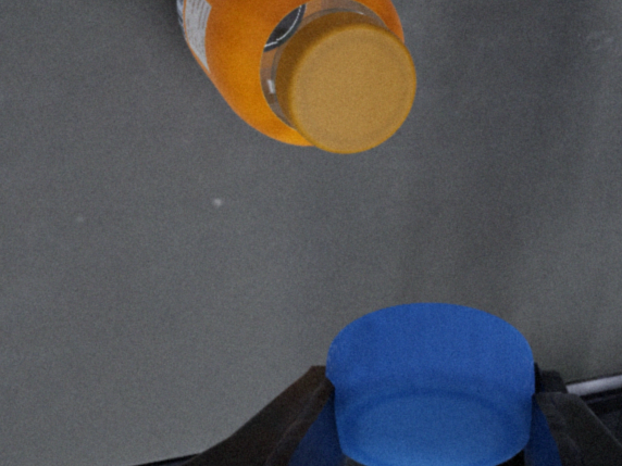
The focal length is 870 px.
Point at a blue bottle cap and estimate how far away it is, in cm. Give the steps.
Pixel: (469, 360)
Endpoints: (335, 390), (535, 390)
Span in pixels = 535 − 335 = 200 px
True span ≈ 2.9 cm
Distance = focal length × true span / span in pixels = 870 × 2.9 / 200 = 12.6 cm
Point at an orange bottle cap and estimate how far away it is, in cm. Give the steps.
Pixel: (340, 55)
Endpoints: (296, 33), (395, 131)
Span in pixels = √((395 − 296)² + (131 − 33)²) = 139 px
True span ≈ 4.0 cm
Distance = focal length × true span / span in pixels = 870 × 4.0 / 139 = 25.0 cm
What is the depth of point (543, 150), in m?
0.433
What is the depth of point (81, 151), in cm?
33.9
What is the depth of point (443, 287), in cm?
44.4
